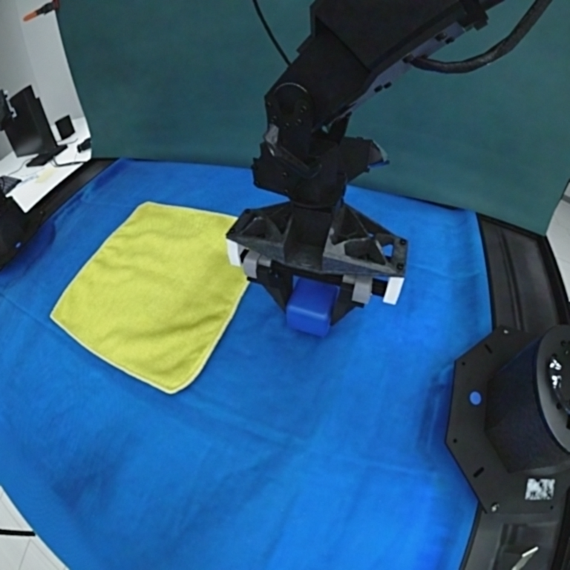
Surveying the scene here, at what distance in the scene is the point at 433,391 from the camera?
0.884 feet

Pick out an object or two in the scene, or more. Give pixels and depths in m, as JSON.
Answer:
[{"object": "speaker", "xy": [64, 133], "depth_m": 1.061}, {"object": "screen", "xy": [26, 134], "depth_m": 0.781}, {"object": "yellow towel", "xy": [120, 300], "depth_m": 0.363}]

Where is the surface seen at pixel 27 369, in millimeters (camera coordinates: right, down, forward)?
(-380, 126, 292)

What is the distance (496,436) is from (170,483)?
0.307 m

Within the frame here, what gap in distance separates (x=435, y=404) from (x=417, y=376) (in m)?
0.038

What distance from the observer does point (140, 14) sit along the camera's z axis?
35.0cm

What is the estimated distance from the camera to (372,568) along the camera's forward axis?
0.529ft

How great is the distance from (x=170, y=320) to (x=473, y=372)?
0.349 metres

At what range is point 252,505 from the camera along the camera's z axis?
210 mm

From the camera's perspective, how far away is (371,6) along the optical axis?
2.43 inches

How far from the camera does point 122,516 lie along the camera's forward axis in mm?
191

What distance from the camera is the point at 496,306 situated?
13.06 inches

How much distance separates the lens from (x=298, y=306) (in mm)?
287

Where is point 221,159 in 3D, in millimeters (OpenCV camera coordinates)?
(-138, -274, 576)

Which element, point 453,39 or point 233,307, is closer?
point 453,39

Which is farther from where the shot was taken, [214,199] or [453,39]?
[214,199]

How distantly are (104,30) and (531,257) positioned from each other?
1.027 meters

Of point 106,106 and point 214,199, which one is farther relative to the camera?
point 106,106
